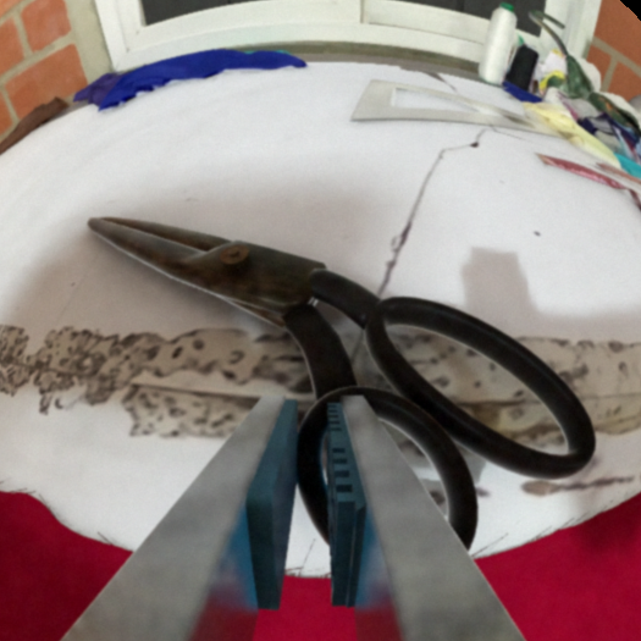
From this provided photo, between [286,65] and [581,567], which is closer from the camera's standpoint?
[581,567]

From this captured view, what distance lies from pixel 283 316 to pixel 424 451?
0.195ft

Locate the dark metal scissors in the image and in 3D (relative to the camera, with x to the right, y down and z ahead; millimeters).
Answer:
(241,265), at (-28, -20, 110)

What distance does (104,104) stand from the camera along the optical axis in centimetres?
33.5

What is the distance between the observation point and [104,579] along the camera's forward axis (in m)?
0.064

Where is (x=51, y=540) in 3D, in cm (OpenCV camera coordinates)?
(-10.2, 8.3, 6.8)

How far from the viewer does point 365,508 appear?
0.031 meters

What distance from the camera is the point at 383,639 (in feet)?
0.052

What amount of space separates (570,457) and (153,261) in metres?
0.164

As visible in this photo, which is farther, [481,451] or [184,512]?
[481,451]

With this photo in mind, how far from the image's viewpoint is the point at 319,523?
0.060 metres

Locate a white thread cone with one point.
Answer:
(496, 45)

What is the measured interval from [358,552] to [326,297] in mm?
80

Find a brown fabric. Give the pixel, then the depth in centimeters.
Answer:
(51, 110), 41.6 centimeters

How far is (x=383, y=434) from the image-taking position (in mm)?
50

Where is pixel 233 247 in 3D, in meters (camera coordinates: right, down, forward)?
(-0.032, -0.027, 0.111)

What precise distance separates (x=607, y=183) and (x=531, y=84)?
1.132 ft

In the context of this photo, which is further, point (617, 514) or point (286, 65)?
point (286, 65)

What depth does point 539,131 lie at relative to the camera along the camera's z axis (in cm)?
26.6

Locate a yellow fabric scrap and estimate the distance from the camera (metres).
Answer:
(548,112), 0.303 metres

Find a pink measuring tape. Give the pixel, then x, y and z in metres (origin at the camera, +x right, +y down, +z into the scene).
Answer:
(552, 161), at (0.221, -0.154, 0.220)

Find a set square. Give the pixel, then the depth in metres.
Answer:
[375, 93], 0.279 metres

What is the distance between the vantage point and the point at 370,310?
9.6cm
